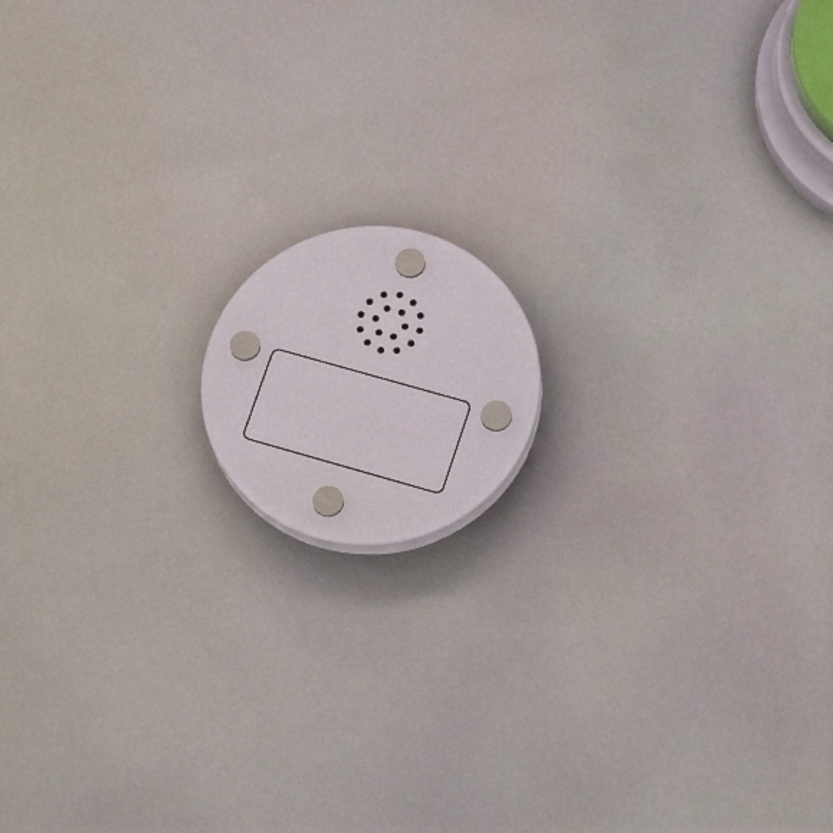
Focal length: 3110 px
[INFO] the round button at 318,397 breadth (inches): 3.4
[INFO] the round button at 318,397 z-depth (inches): 31.4
